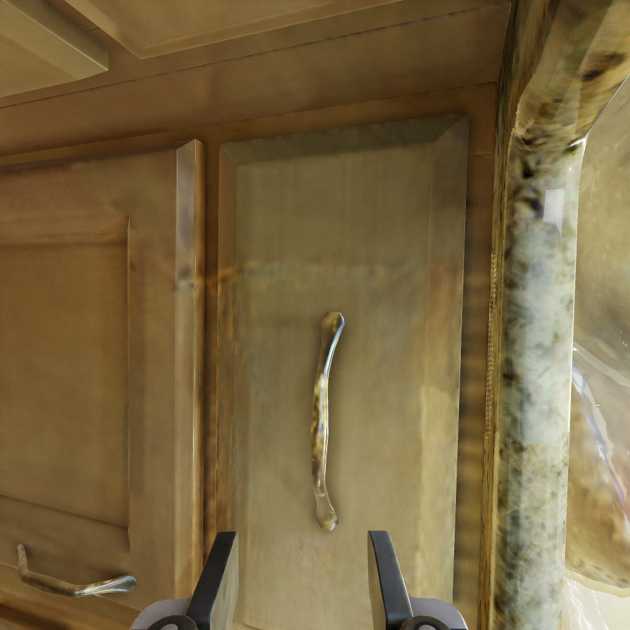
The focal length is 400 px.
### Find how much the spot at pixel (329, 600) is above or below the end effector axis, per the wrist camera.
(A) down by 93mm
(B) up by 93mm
A

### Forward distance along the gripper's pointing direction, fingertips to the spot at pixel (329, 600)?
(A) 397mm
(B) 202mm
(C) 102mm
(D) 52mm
C

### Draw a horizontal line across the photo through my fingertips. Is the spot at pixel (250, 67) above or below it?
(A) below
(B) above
B

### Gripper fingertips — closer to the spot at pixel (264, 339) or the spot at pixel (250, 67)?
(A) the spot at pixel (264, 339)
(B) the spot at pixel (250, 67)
A

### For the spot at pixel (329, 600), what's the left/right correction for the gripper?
Right by 12mm.

